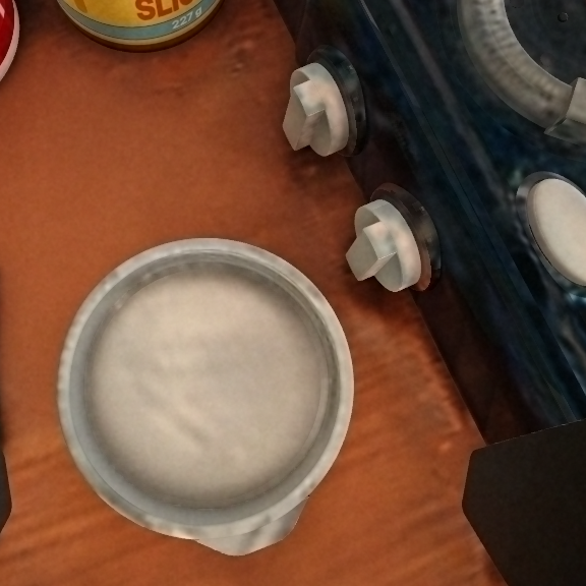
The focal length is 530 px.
The gripper is lined up with the white stove button once it moves 90 mm right and 20 mm up.
To point right at the stove knob at (324, 127), I need to shift 29 mm right and 51 mm up.
The alignment correction needed for the point at (287, 27) in the tool frame is 22 mm right and 85 mm up.
Along where the gripper points, the separation between its tips and the point at (302, 97) is 95 mm.
